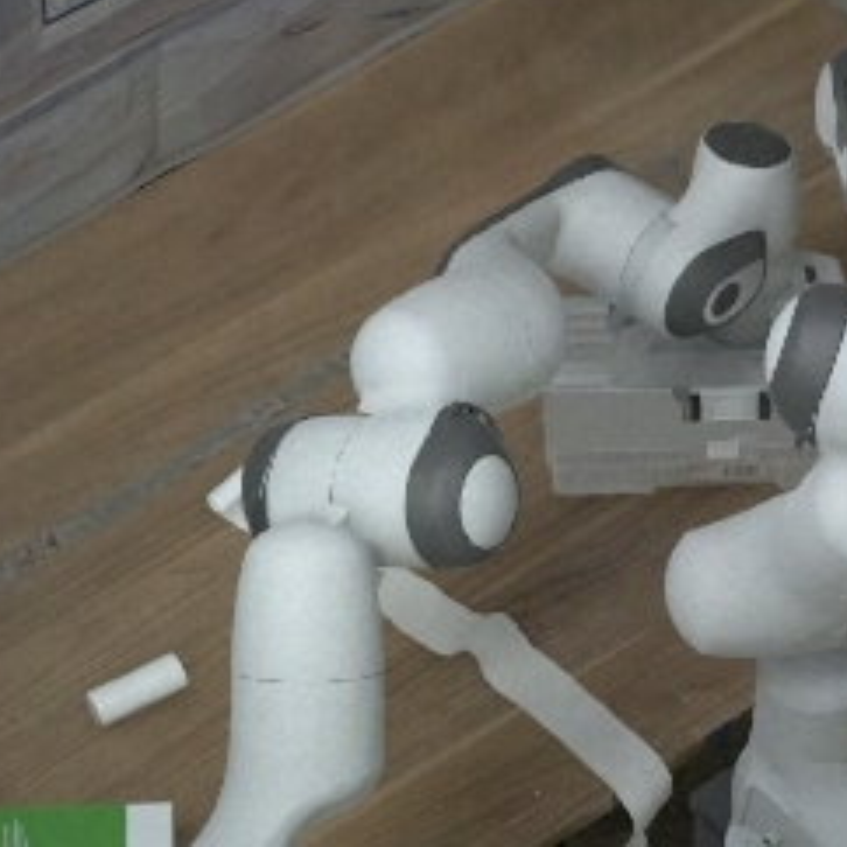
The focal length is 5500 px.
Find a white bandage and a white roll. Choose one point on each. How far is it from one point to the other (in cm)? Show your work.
White bandage: pixel (568, 698), depth: about 449.6 cm
White roll: pixel (110, 705), depth: about 445.8 cm
Gap across the image: about 37.1 cm
Depth gap = 449.6 - 445.8 = 3.8 cm
Straight-line distance = sqrt(gap across the image^2 + depth gap^2) = sqrt(37.1^2 + 3.8^2) = 37.3 cm
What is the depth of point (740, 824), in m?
4.397
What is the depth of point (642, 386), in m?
4.443
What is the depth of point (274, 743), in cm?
391.2
